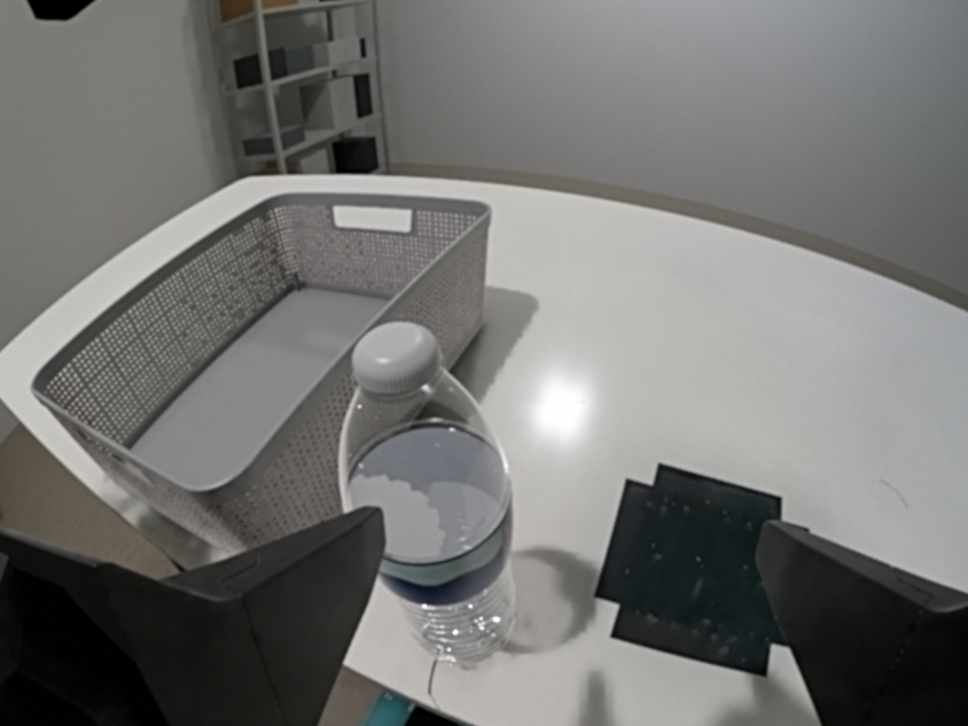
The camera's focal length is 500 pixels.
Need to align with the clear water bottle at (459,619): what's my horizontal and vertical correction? Left 1.8 inches / down 3.4 inches.
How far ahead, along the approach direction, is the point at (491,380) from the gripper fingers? 13.2 inches.
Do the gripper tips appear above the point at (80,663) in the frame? Yes.
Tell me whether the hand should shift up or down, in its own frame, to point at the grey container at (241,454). Down.
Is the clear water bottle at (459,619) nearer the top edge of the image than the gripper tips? No.
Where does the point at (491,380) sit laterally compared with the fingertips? Left 2.1 inches.
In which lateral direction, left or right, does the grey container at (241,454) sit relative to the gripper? Left.
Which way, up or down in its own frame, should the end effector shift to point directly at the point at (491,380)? Down.
